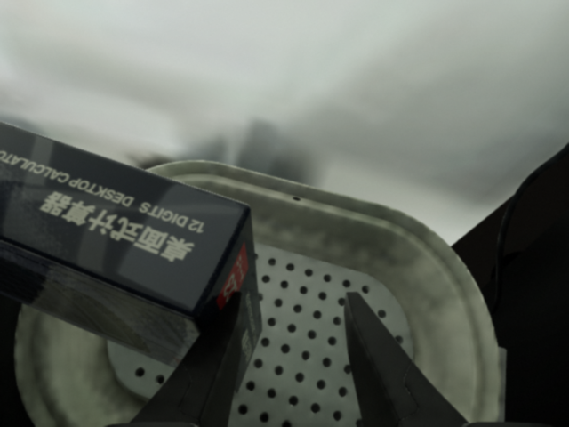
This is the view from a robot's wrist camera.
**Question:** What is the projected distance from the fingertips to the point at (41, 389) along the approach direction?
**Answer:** 4.4 cm

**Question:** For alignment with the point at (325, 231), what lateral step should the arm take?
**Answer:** 3.1 cm right

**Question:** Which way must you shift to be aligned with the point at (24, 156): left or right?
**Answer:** left

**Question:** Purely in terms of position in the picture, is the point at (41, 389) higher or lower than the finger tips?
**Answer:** lower

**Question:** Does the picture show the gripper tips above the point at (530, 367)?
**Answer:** yes

